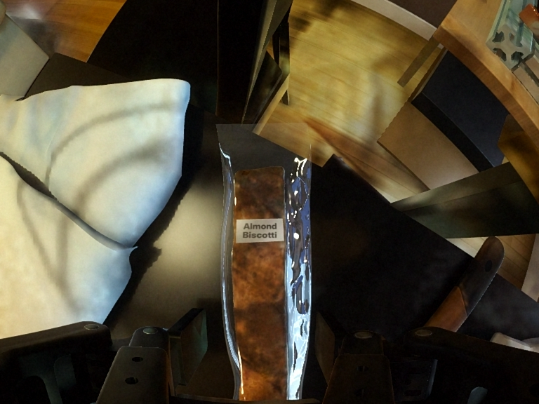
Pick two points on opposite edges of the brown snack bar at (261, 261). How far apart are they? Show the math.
True span ≈ 4.4 cm
Opposite edges: (219, 262), (311, 260)
Span in pixels = √((311 - 219)² + (262 - 260)²) = 92 px
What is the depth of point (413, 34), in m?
1.02
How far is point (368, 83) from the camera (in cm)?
97.0
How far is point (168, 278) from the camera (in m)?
0.13
